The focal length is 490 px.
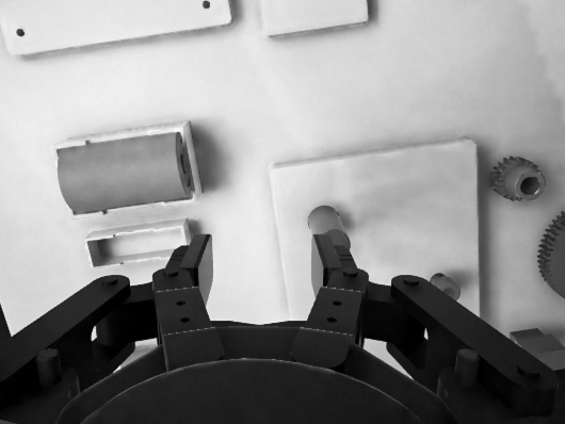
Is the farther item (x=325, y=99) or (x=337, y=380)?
(x=325, y=99)

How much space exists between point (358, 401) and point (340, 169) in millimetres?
189

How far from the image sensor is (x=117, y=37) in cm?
23.2

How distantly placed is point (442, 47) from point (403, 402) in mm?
197

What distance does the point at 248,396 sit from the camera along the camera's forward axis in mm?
65

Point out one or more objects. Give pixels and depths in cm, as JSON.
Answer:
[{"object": "thick grey cylinder", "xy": [111, 166], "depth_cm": 22.7}, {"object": "small grey gear", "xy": [511, 175], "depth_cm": 25.5}]

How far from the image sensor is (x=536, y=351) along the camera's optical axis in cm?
27.6

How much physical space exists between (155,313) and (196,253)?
0.03 metres

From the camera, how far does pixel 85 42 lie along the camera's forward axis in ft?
0.76

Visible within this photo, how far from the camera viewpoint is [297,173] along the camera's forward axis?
251mm

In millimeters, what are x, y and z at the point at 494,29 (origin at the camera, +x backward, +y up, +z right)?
(-246, 91, 105)

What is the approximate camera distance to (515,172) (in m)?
0.25

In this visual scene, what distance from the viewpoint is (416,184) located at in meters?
0.26

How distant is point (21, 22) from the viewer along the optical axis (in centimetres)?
22.8

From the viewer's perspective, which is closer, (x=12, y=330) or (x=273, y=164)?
(x=273, y=164)

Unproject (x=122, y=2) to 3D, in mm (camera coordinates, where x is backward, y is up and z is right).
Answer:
(-228, 99, -76)

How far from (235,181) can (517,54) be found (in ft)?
0.52

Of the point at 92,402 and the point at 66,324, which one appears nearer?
the point at 92,402
